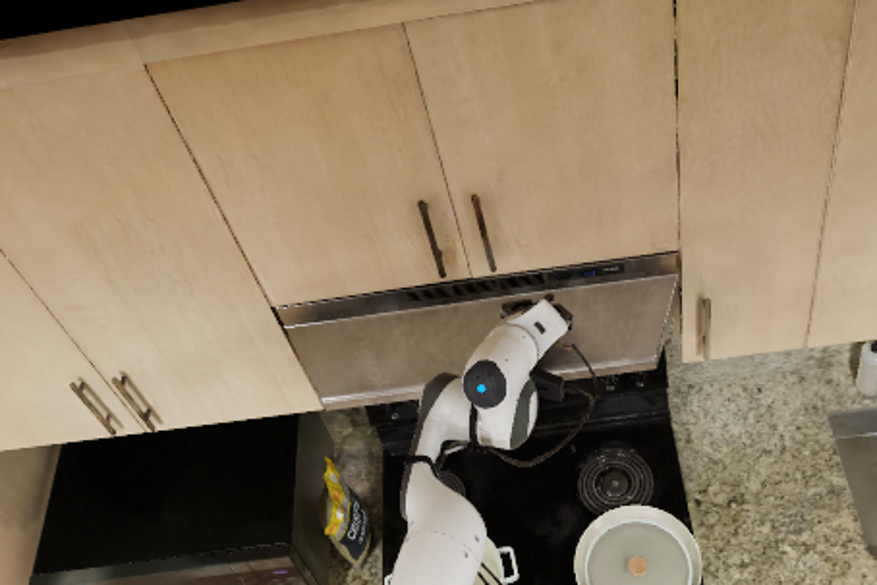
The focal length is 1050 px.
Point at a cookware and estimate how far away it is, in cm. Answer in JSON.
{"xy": [677, 528], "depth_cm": 246.2}
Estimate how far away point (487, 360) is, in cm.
153.3
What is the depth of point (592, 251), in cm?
189.4
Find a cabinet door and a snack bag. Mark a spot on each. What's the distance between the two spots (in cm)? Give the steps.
Cabinet door: at (267, 120), depth ≈ 161.6 cm
Snack bag: at (337, 502), depth ≈ 247.6 cm
Difference across the image ≈ 82.9 cm
Depth difference = 247.6 − 161.6 = 86.0 cm
Straight-line distance = √(difference across the image² + depth difference²) = √(82.9² + 86.0²) = 119.5 cm
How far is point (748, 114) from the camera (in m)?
1.65
